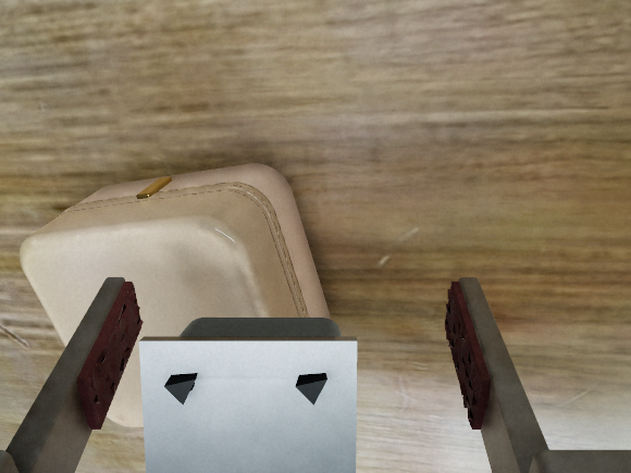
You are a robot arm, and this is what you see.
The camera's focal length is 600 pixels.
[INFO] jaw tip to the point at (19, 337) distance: 22 cm.
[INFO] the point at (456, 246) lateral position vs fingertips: 6 cm right.
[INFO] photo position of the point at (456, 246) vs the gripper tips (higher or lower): Higher.
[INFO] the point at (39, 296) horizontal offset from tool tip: 10 cm left.
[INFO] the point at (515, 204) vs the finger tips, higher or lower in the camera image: Higher.
